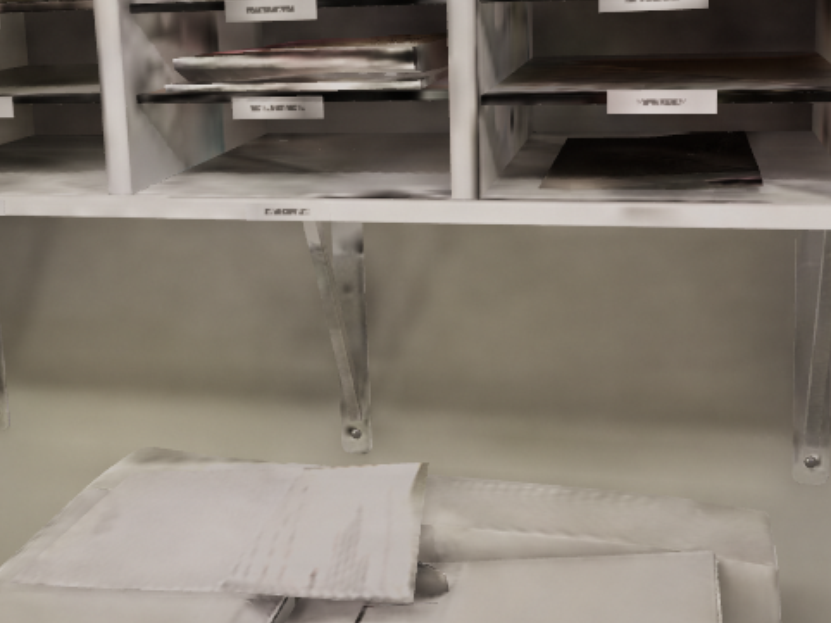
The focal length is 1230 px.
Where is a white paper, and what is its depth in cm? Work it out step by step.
Position in the image: (143, 527)
Edges: (81, 518), (420, 533)
Apparent size = √((420 - 81)² + (533 - 518)²) = 339 px
True size ≈ 25.5 cm
Depth = focal length × true size / apparent size = 1230 × 25.5 / 339 = 92.5 cm
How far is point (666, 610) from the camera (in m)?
0.79
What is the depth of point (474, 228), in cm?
111.7
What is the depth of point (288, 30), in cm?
112.3
